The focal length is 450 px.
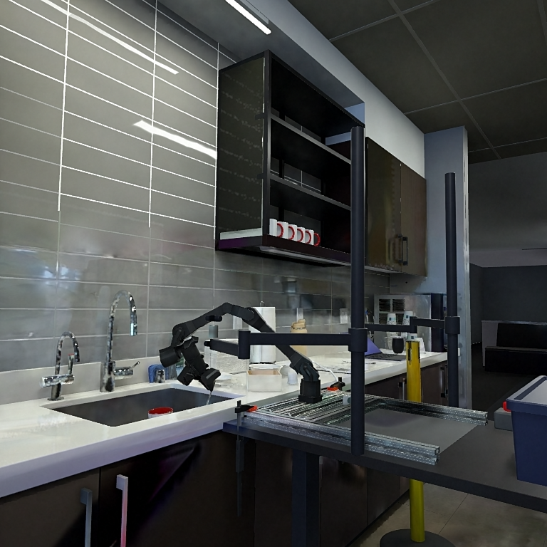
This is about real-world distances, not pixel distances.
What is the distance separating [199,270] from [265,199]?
467 mm

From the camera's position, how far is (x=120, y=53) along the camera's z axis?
1.866 metres

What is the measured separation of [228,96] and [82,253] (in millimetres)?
1123

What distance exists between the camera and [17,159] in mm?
1519

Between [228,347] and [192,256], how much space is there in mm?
1078

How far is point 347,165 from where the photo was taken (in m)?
2.832

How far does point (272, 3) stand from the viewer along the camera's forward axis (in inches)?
86.01

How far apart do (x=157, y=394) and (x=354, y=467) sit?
1.015 meters

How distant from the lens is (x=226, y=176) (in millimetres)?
2254

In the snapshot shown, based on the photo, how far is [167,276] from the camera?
2025mm

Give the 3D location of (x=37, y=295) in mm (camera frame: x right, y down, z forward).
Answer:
(-816, 78, 1557)

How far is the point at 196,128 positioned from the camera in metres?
2.203

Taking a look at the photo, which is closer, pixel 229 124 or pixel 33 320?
pixel 33 320

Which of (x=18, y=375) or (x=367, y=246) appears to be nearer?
(x=18, y=375)

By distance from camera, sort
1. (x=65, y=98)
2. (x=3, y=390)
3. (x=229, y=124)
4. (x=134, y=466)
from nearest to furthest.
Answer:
(x=134, y=466), (x=3, y=390), (x=65, y=98), (x=229, y=124)

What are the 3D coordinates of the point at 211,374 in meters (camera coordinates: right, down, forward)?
(-0.215, 0.351, 1.556)

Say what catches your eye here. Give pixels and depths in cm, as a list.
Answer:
- small chrome tap [66, 379]: 154.8 cm
- wall cabinet door [382, 251]: 312.7 cm
- faucet [110, 327]: 170.5 cm

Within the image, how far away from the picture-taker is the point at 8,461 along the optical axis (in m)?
0.930
